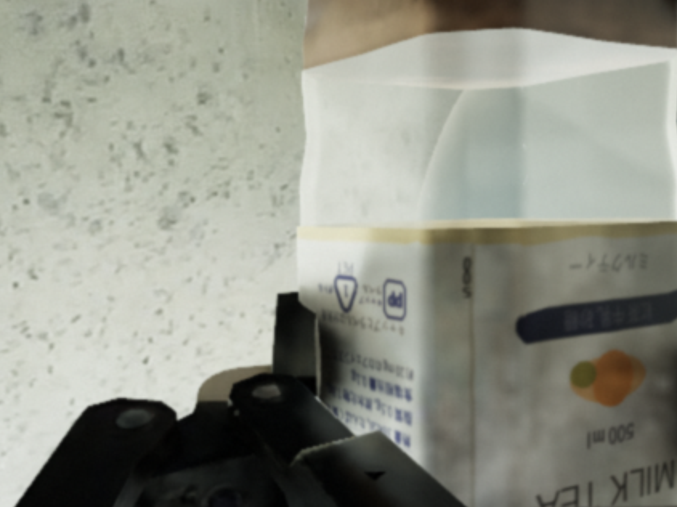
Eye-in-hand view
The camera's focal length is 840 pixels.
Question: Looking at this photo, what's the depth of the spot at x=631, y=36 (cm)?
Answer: 13.4 centimeters

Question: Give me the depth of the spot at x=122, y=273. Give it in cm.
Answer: 36.1 centimeters

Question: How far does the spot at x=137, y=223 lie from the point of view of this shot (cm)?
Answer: 36.3 centimeters

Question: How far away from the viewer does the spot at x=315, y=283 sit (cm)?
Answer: 15.2 centimeters

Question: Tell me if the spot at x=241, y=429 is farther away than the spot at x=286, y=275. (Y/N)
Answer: N

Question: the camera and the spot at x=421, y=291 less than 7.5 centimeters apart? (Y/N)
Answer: N

